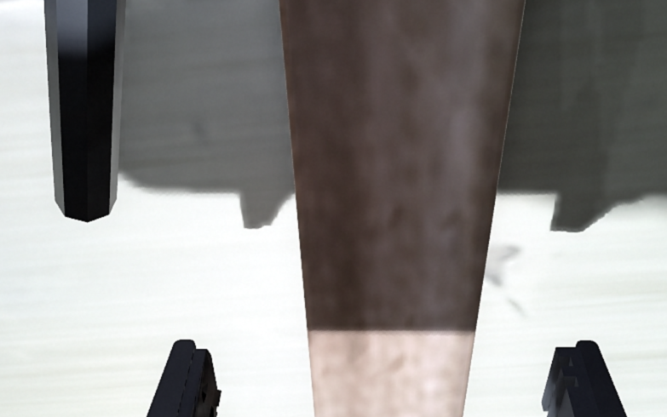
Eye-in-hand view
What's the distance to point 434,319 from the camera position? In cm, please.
12.0 centimetres.
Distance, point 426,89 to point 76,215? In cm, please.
4.7 centimetres.
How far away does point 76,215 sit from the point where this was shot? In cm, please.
8.4 centimetres.
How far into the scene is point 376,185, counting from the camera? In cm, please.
10.2 centimetres.
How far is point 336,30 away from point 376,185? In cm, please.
2.6 centimetres.
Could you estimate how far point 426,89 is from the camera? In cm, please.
9.1 centimetres.
